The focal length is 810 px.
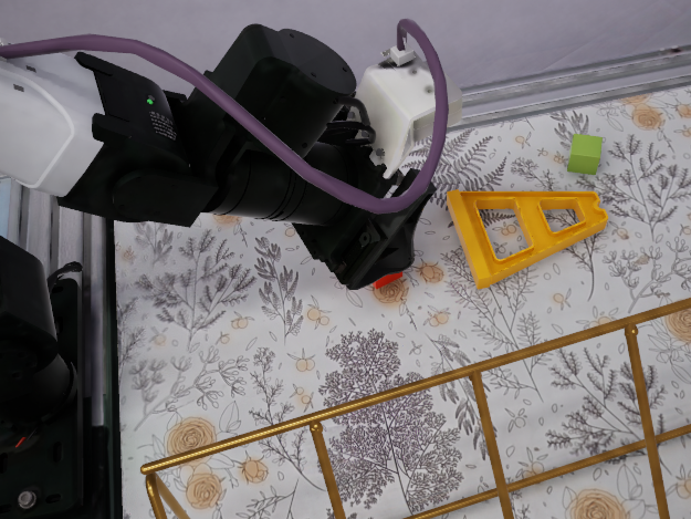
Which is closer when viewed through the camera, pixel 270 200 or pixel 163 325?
pixel 270 200

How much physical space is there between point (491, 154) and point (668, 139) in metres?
0.165

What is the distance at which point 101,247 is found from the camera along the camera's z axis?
73.7 cm

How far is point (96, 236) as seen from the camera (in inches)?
29.30

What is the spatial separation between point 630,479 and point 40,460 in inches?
16.90

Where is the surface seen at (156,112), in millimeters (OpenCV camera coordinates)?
(-107, -83, 459)

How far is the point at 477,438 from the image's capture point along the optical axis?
60.8 centimetres

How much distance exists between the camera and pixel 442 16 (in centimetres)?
81.7

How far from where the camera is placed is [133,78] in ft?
1.532

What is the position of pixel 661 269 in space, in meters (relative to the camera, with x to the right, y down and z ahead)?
(0.265, 0.008, 0.679)

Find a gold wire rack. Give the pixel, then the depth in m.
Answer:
(171, 501), 0.426 m

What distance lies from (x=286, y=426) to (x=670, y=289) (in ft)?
1.330

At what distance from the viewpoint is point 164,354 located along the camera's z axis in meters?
0.669

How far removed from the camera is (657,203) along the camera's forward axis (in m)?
0.718

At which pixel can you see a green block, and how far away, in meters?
[587, 155], 0.722 meters

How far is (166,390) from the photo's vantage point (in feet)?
2.136

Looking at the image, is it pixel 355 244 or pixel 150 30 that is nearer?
pixel 355 244

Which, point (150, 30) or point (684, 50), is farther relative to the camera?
point (684, 50)

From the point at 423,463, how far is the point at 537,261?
0.203 m
